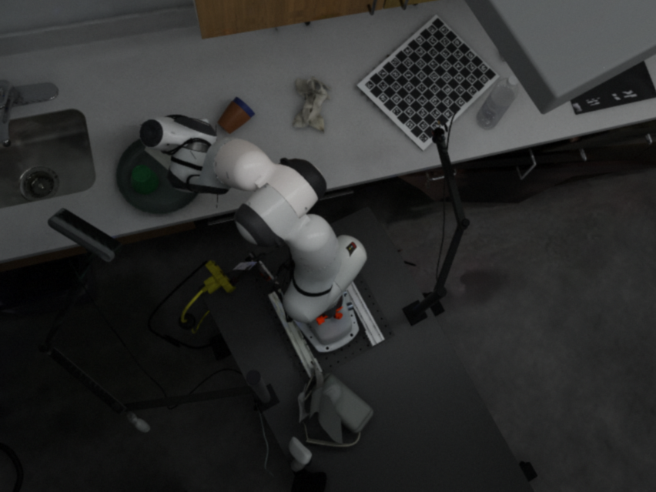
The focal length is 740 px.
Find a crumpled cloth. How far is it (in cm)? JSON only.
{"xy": [312, 118], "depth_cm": 227.7}
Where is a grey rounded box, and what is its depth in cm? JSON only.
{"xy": [341, 399], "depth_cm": 206.5}
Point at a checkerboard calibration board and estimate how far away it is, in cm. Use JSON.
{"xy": [409, 81], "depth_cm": 237.4}
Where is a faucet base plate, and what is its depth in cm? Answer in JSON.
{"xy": [29, 93], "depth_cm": 217.1}
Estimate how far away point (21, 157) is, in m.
2.275
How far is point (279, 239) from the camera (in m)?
1.582
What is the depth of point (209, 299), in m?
2.169
